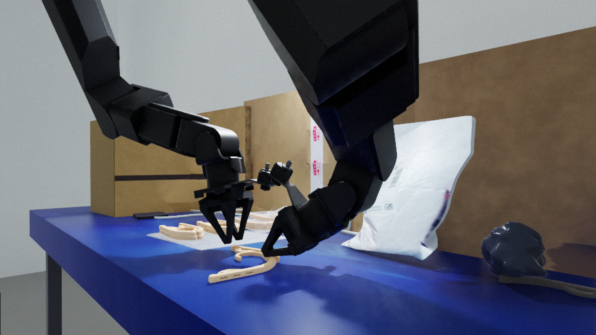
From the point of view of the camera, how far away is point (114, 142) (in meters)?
1.14

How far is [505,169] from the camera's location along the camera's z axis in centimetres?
65.2

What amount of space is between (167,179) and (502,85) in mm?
976

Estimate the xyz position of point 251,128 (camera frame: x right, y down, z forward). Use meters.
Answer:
(-0.145, -0.123, 1.205)

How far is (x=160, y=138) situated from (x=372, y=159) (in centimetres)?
45.0

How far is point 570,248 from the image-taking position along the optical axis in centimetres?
58.3

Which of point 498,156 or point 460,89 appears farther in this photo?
point 460,89

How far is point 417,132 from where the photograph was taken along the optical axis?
29.14 inches

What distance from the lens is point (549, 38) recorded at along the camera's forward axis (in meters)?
0.60

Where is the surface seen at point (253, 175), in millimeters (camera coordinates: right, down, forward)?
(-139, 25, 1199)

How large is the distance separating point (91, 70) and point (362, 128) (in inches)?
25.69

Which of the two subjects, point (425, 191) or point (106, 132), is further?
point (106, 132)

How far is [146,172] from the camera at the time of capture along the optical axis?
3.908 ft

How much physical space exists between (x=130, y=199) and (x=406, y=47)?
41.43 inches

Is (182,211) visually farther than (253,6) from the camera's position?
Yes

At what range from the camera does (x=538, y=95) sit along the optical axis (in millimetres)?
615

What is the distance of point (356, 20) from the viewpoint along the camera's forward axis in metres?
0.27
